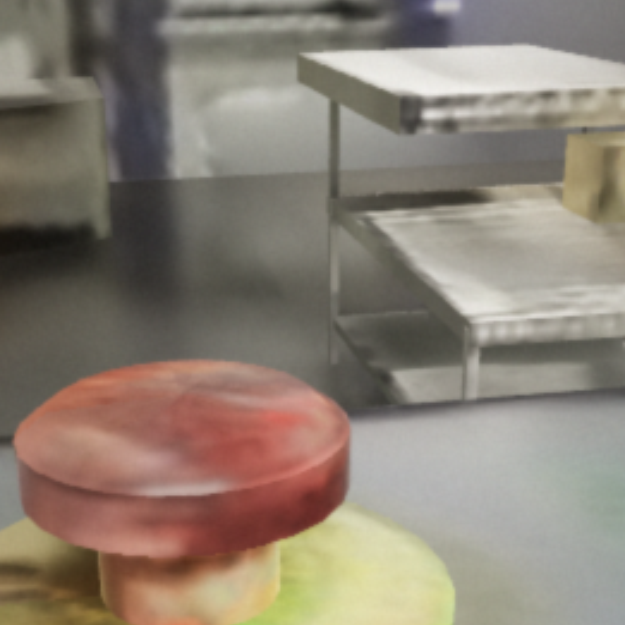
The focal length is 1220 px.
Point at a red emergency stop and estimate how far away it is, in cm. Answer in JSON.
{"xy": [152, 453], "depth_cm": 12.6}
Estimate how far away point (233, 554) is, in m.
0.138
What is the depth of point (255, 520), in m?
0.127
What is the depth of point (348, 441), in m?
0.138
